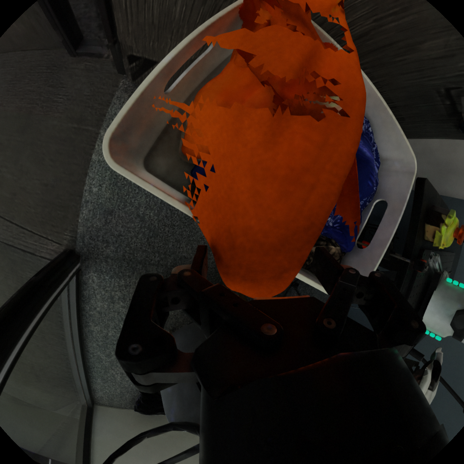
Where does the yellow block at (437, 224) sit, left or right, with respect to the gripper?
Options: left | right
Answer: right
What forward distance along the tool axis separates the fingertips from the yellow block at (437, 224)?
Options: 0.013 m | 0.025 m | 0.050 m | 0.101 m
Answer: 0.101 m
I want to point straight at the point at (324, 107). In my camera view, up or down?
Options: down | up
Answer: up
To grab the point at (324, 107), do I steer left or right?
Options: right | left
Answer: right
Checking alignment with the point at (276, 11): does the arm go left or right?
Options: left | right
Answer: right
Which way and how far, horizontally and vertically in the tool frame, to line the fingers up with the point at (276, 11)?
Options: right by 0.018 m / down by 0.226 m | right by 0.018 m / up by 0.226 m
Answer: right by 0.018 m / up by 0.226 m
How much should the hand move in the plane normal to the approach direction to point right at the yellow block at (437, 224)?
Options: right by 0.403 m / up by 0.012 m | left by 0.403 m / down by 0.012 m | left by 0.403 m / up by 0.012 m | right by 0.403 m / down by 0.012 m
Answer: right by 0.403 m / down by 0.012 m
